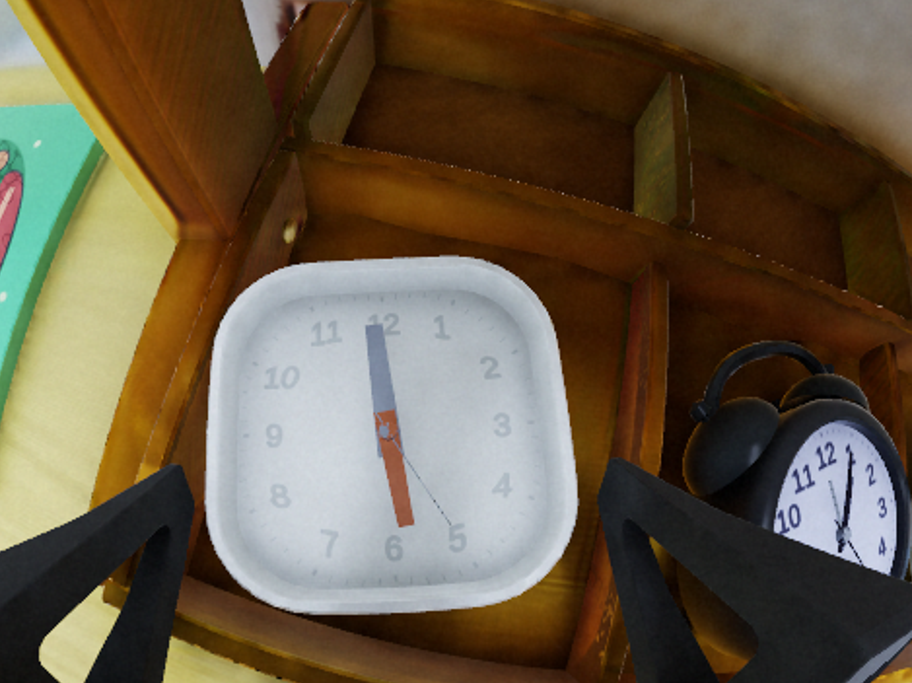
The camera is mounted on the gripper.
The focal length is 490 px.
Fingertips to the white square clock @ (456, 471): how far in m? Round it. Format: JSON -> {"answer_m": 0.02}
distance left right from fingers to the surface at (667, 563) in m? Round it. Format: JSON Positive means right. -> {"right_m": 0.09}
What's the remaining forward stroke to the surface at (664, 100) in m? Round it. Format: JSON -> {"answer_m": 0.10}
Based on this wrist cam shot, is the surface at (702, 442) left of where the TCP is now? Format: JSON -> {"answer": false}
